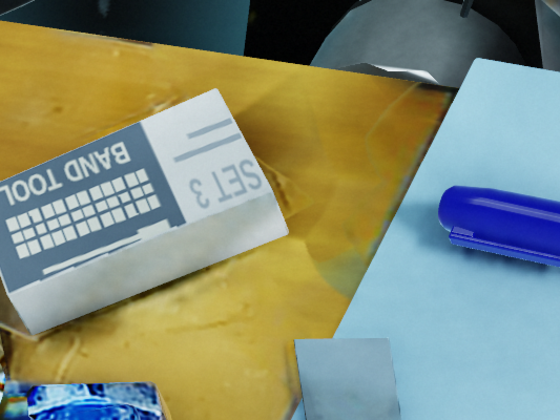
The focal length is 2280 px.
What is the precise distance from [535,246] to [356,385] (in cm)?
6.1

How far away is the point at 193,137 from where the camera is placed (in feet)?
2.151

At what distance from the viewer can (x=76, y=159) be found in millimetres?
662

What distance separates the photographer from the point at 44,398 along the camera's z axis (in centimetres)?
59.9

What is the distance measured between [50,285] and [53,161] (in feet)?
0.144

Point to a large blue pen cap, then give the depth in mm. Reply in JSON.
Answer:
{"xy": [484, 230], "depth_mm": 616}

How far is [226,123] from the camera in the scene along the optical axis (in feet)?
2.152

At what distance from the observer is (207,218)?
2.088 feet

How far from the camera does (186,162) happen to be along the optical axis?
0.650 m

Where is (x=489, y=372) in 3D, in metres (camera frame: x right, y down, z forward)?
(0.055, 0.043, 0.602)

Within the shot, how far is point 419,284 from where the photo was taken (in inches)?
24.64

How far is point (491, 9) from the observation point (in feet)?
2.539

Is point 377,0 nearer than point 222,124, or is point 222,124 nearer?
point 222,124

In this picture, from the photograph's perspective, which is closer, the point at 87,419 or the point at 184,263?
the point at 87,419

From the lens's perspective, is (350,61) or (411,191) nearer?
(411,191)

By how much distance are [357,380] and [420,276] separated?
38 mm

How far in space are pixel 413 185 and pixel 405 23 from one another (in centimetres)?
13.6

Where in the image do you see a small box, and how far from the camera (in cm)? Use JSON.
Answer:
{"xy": [119, 190], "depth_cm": 65.0}

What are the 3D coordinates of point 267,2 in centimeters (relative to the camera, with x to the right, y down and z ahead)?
(-0.6, -10.5, 115.9)
